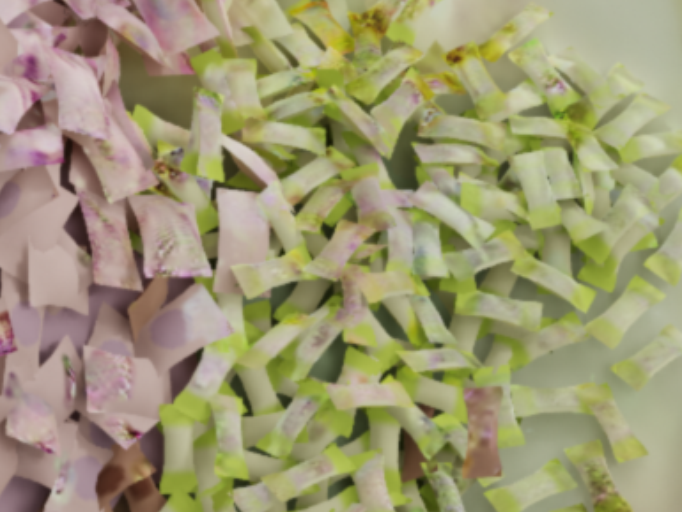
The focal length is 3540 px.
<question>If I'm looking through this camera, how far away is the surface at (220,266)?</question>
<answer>It's 2.16 m away.</answer>
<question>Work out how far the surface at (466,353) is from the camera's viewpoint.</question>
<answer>2.20 m.</answer>
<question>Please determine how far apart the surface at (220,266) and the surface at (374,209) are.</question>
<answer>The distance is about 0.11 m.</answer>
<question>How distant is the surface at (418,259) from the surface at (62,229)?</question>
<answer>Just about 0.23 m.</answer>
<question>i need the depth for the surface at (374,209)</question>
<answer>Roughly 2.20 m.</answer>
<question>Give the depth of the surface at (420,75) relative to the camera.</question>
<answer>Roughly 2.28 m.</answer>
